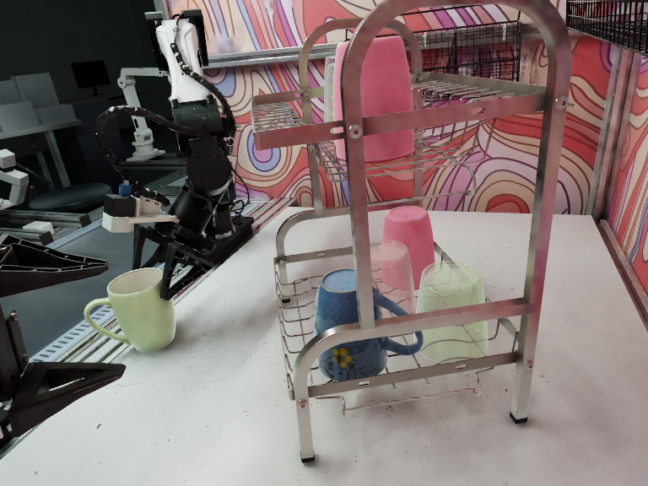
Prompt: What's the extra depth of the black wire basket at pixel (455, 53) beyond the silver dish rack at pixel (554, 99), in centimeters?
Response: 52.9 centimeters.

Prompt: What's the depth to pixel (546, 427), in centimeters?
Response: 45.6 centimeters.

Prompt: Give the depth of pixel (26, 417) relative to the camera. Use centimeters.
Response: 32.3 centimeters.

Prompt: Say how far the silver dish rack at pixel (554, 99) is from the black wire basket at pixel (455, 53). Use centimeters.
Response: 59.6 centimeters.

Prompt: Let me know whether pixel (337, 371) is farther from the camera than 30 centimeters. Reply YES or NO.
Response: YES.

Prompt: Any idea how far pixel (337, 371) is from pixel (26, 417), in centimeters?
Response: 27.0 centimeters.

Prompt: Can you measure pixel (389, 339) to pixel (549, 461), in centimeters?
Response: 18.7 centimeters.

